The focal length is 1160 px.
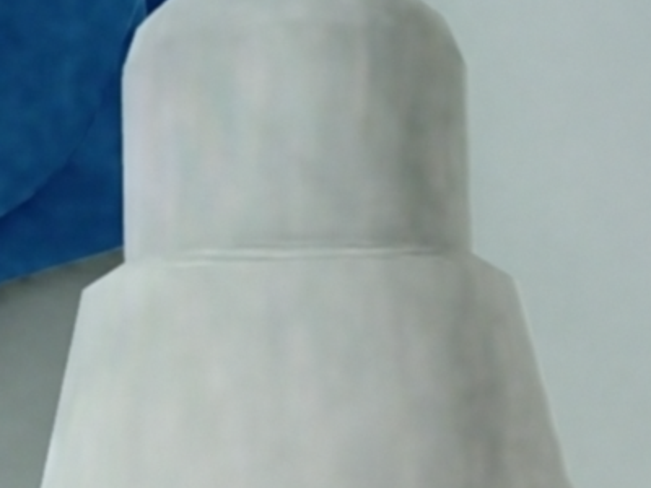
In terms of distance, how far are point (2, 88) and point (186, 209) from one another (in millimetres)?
75

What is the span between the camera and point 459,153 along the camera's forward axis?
81 mm

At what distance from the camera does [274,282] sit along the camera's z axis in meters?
0.070

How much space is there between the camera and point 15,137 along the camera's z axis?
0.480 ft

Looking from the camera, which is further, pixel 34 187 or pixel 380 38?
pixel 34 187

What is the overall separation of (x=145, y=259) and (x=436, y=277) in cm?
2.0

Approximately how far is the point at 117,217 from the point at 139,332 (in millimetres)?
84

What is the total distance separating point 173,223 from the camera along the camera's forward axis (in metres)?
0.077

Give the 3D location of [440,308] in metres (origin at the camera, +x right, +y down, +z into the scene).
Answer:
(0.007, 0.004, 0.072)

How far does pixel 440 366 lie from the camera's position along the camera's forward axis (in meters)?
0.070

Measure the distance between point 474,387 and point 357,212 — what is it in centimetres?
1.4

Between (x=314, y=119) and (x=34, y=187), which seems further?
(x=34, y=187)

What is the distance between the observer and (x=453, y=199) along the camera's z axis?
80 mm

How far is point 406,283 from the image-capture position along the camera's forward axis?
0.071 m

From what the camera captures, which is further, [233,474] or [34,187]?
[34,187]

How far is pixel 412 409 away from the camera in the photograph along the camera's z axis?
0.068 m

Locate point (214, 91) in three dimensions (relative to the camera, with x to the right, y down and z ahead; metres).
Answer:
(-0.007, -0.010, 0.076)

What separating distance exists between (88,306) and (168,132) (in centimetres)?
1.3

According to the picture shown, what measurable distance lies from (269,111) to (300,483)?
0.024 metres

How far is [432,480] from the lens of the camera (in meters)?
0.067

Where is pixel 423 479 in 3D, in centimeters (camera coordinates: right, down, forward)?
(0.6, 1.4, 6.7)
